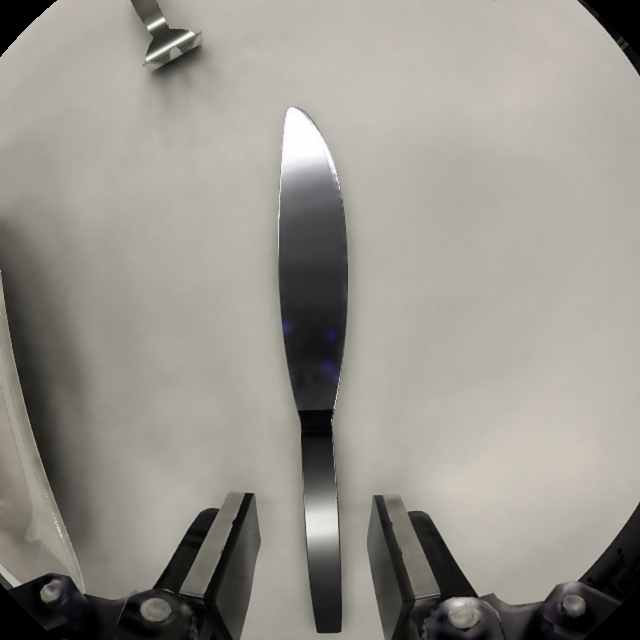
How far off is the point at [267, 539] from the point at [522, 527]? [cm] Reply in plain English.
Approximately 10.0 cm.
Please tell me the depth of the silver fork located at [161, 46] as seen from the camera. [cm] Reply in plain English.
6.9 cm from the camera.
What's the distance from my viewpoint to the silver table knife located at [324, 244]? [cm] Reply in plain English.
Depth: 7.0 cm.
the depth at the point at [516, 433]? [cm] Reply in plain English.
Maybe 7.3 cm.
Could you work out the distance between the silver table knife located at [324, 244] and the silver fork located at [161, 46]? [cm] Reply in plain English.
It's about 12.2 cm.
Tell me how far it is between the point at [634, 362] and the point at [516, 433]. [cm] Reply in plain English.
~8.1 cm
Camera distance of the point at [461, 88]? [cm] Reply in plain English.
7.1 cm.
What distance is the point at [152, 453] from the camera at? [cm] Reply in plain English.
Somewhere near 7.4 cm.
